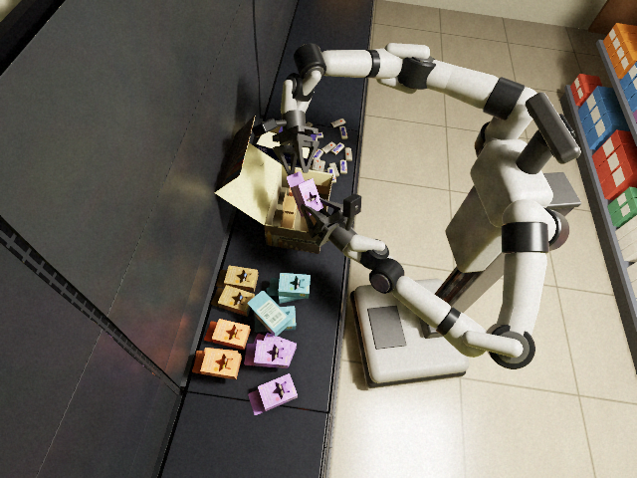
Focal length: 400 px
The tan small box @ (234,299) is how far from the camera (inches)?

40.4 inches

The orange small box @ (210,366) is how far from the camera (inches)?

34.5 inches

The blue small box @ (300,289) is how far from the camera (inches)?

38.8 inches

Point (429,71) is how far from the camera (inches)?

38.1 inches

